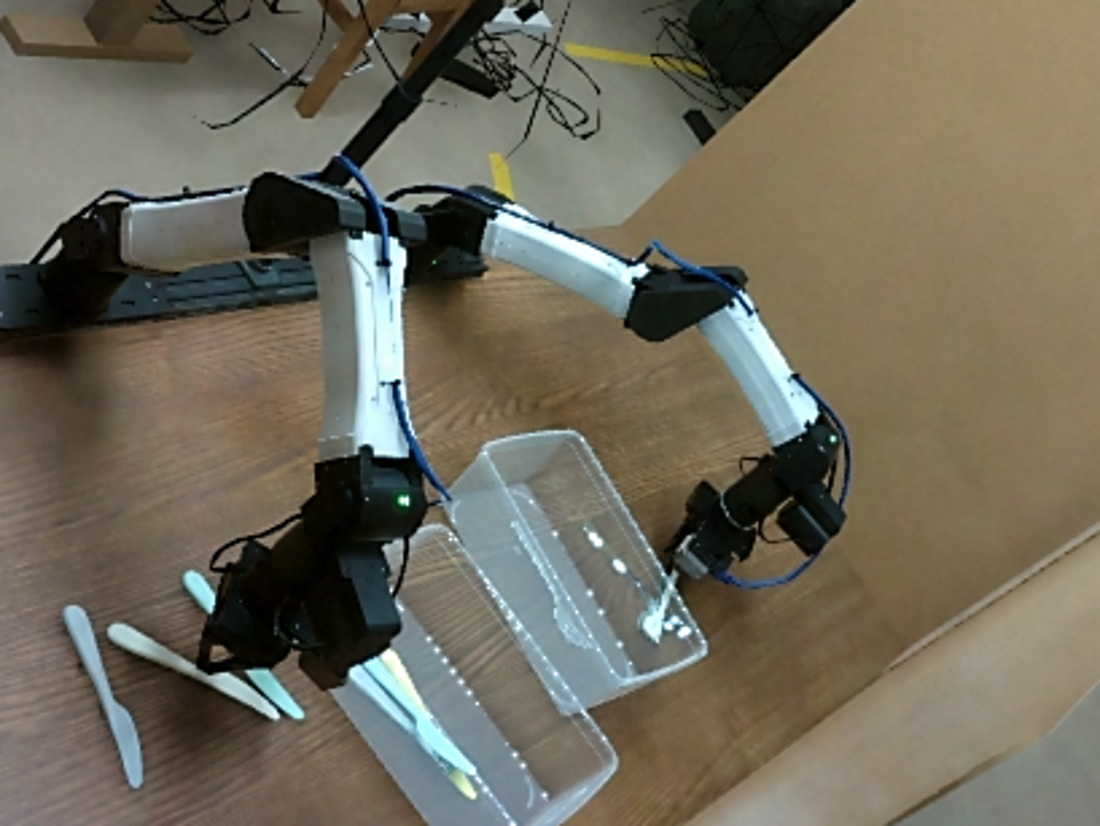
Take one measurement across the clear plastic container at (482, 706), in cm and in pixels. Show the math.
Physical size ≈ 19.7 cm
Edges: (379, 759), (534, 642)
Size in the image = √((534 - 379)² + (759 - 642)²) = 194 px
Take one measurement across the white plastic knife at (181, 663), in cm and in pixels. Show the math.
Physical size ≈ 16.4 cm
Edges: (107, 628), (271, 706)
Size in the image = √((271 - 107)² + (706 - 628)²) = 182 px
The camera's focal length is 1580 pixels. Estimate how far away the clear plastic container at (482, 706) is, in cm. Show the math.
Distance from the camera = focal length · physical size / size in the image = 1580 · 19.7 / 194 = 160.4 cm
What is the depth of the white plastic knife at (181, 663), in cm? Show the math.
Distance from the camera = focal length · physical size / size in the image = 1580 · 16.4 / 182 = 142.4 cm
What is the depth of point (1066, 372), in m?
2.168
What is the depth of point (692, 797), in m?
1.810
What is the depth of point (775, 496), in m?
1.933
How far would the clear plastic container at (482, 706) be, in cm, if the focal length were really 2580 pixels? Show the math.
Distance from the camera = focal length · physical size / size in the image = 2580 · 19.7 / 194 = 262.0 cm
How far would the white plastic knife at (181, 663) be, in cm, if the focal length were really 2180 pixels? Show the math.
Distance from the camera = focal length · physical size / size in the image = 2180 · 16.4 / 182 = 196.4 cm
